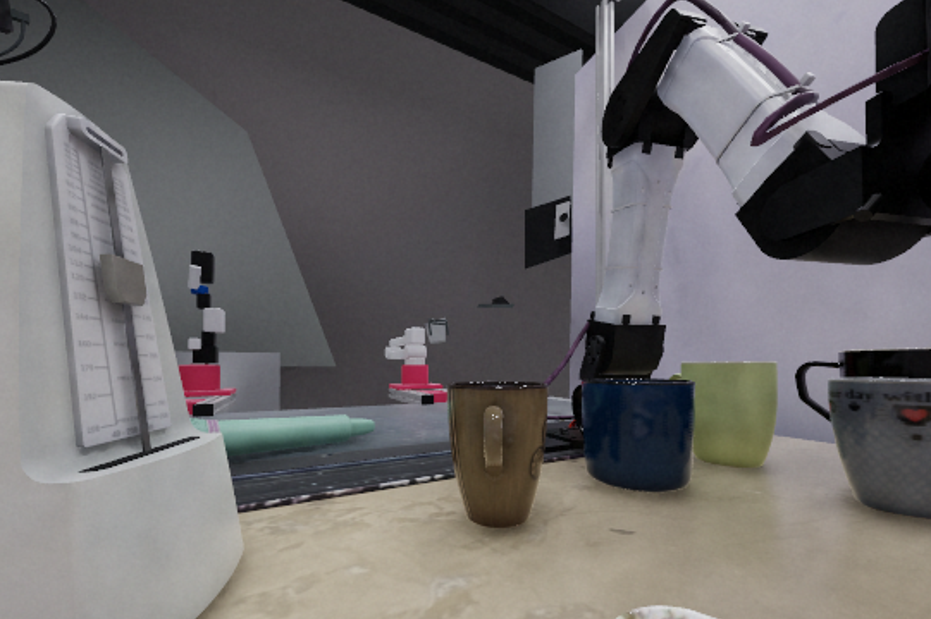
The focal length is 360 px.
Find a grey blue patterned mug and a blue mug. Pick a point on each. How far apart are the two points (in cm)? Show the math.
Grey blue patterned mug: at (928, 437), depth ≈ 22.1 cm
Blue mug: at (641, 449), depth ≈ 27.3 cm
Offset in the image plane ≈ 15.4 cm
Depth offset = 27.3 - 22.1 = 5.2 cm
Distance = sqrt(offset in the image plane^2 + depth offset^2) = sqrt(15.4^2 + 5.2^2) = 16.3 cm
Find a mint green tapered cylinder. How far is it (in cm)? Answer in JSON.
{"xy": [253, 434], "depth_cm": 35.1}
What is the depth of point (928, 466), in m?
0.223
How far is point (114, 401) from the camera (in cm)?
13.7
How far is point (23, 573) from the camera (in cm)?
10.1
